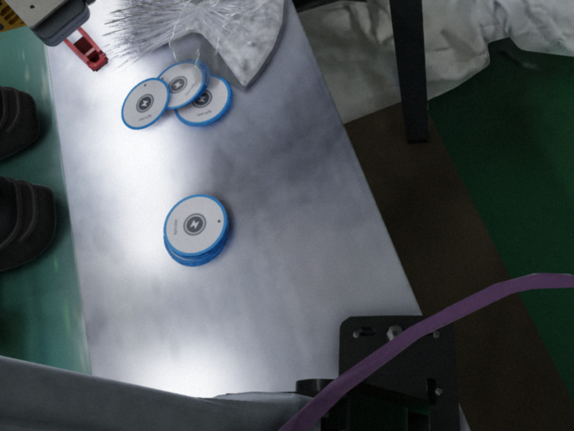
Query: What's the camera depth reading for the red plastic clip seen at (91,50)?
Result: around 0.559 m
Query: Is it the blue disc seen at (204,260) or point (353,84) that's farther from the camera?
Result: point (353,84)
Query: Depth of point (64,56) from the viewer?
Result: around 0.576 m
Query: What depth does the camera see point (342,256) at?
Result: around 0.430 m
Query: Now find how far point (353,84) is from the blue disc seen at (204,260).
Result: around 0.823 m
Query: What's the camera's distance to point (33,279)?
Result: around 0.513 m
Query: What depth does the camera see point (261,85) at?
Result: around 0.508 m
